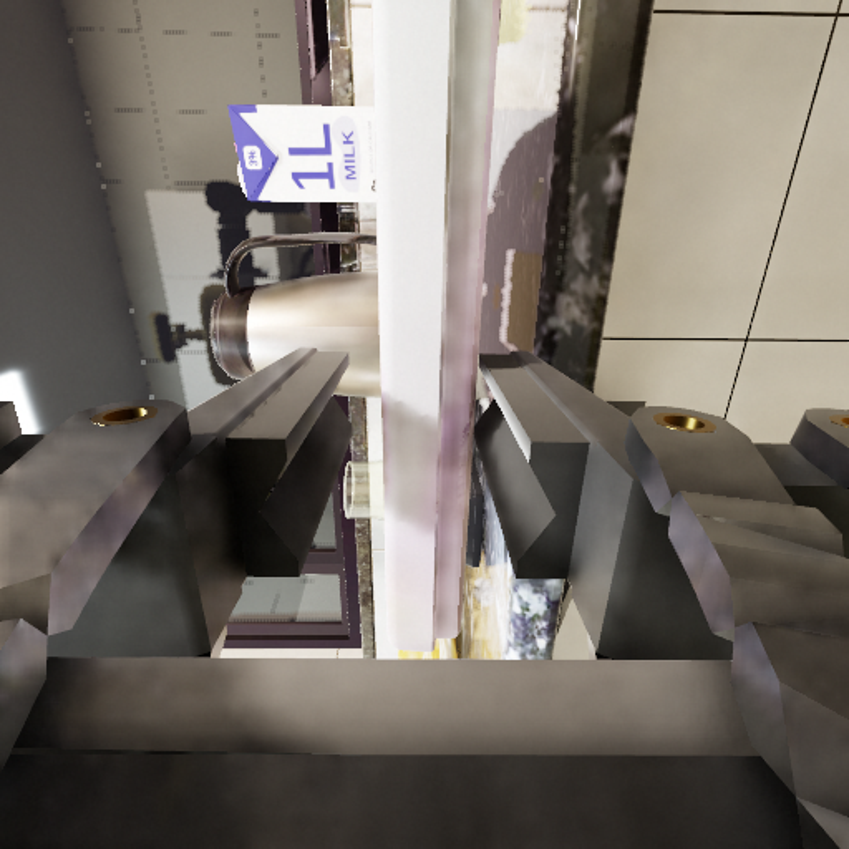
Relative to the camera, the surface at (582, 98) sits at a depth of 11.8 cm.
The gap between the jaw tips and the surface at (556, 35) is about 11.1 cm.
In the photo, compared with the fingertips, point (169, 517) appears lower.
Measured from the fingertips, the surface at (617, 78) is 9.9 cm away.
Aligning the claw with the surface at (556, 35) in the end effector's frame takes 4.0 cm right and 9.0 cm up.
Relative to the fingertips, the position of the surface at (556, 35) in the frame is higher.
